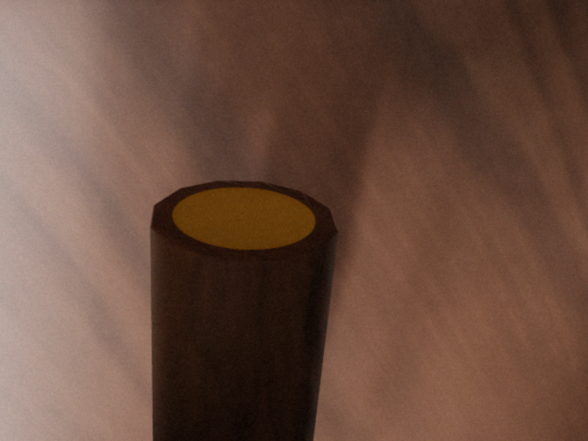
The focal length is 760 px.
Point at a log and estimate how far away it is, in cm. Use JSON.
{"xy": [267, 358], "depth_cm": 7.1}
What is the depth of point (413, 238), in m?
0.16
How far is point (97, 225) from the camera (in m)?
0.15
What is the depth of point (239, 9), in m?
0.14
